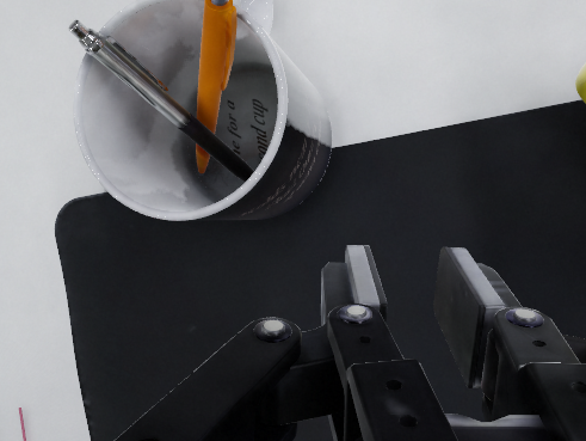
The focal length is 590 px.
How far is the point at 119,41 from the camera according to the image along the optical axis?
242 mm

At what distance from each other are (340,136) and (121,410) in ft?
0.681

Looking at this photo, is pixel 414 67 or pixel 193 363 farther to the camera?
pixel 193 363

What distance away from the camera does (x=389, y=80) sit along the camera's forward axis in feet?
1.007

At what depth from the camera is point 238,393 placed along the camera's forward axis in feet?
0.333

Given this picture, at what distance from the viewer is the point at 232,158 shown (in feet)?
0.923

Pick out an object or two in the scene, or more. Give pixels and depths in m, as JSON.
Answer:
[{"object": "silver black pen", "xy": [117, 56], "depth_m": 0.231}, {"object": "orange pen", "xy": [209, 86], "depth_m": 0.246}]

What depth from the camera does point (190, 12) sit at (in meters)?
0.241

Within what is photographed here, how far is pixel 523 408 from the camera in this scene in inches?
4.12

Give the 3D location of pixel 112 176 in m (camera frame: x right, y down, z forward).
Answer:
(-0.073, -0.018, 0.241)

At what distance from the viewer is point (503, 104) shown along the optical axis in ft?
0.967

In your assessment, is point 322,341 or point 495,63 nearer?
point 322,341

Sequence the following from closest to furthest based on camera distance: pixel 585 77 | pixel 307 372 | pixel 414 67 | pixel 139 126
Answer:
pixel 307 372, pixel 585 77, pixel 139 126, pixel 414 67

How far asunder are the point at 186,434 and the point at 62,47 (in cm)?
31.4

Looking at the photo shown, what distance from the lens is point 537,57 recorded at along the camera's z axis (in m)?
0.290

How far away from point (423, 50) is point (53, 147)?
220mm

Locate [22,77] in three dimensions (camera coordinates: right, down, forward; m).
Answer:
(-0.162, -0.086, 0.357)

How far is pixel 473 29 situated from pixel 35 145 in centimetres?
25.8
